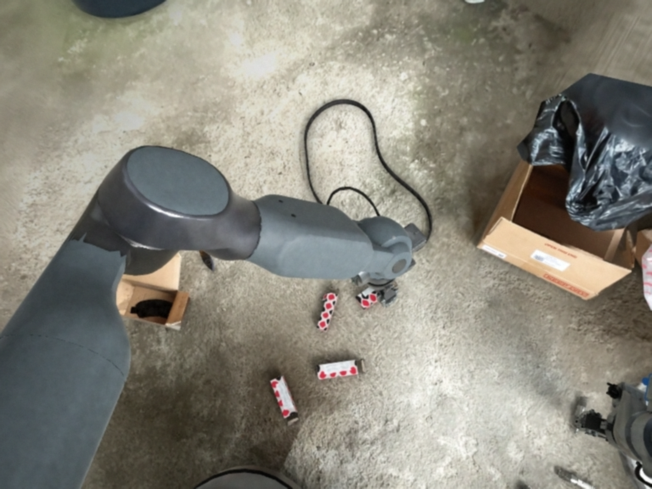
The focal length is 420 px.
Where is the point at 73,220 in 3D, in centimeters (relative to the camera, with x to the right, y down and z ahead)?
(-66.5, -6.4, 109.9)

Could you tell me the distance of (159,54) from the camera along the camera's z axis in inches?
50.02

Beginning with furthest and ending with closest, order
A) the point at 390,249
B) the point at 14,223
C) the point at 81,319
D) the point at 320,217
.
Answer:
the point at 14,223 > the point at 390,249 > the point at 320,217 > the point at 81,319

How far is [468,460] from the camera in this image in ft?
2.746

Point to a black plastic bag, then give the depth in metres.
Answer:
(612, 131), 0.805 metres

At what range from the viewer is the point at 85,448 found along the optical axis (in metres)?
0.255

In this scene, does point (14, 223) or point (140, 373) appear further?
point (14, 223)

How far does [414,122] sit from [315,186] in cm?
32.0

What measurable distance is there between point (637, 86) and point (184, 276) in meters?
1.075

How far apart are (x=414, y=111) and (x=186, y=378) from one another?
88.1cm

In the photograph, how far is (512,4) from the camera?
1224 millimetres

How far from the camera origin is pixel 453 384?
0.887 metres

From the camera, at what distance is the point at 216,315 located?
3.217 ft

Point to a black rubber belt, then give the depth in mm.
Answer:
(350, 102), 1143 mm

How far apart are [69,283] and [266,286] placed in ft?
2.267

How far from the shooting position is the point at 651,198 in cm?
81.5

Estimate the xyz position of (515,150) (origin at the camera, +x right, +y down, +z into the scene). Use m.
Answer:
(0.483, -0.239, 1.062)

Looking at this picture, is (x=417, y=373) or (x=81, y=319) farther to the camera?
(x=417, y=373)

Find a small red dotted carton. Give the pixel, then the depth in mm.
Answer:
[331,368], 896 mm

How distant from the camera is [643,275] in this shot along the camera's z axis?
0.790 meters
